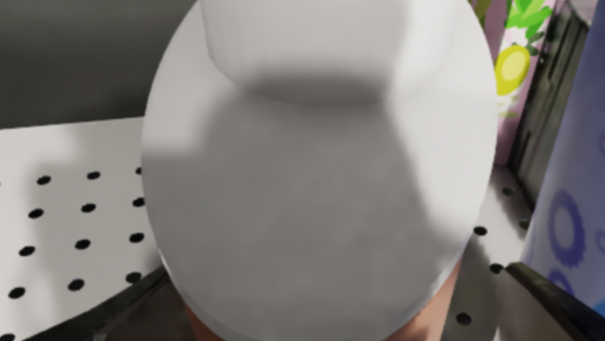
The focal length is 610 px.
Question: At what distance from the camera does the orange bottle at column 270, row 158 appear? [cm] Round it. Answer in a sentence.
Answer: The orange bottle at column 270, row 158 lies at roughly 8 centimeters from the camera.

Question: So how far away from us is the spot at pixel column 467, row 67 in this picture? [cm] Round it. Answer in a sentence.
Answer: The z-distance from the camera to the spot at pixel column 467, row 67 is 9 centimeters.

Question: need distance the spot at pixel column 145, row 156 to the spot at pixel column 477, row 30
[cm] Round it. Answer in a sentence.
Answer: The real-world distance between the spot at pixel column 145, row 156 and the spot at pixel column 477, row 30 is approximately 6 centimeters.

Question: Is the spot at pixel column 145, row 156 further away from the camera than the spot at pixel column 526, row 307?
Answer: No.

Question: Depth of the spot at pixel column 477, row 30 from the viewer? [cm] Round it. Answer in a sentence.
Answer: The camera sees the spot at pixel column 477, row 30 at a depth of 10 centimeters.

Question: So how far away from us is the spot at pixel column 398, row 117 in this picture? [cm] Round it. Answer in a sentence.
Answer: The distance from the camera to the spot at pixel column 398, row 117 is 8 centimeters.

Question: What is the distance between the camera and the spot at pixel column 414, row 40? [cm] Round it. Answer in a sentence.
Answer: The distance between the lens and the spot at pixel column 414, row 40 is 8 centimeters.

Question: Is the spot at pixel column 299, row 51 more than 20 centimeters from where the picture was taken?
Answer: No.

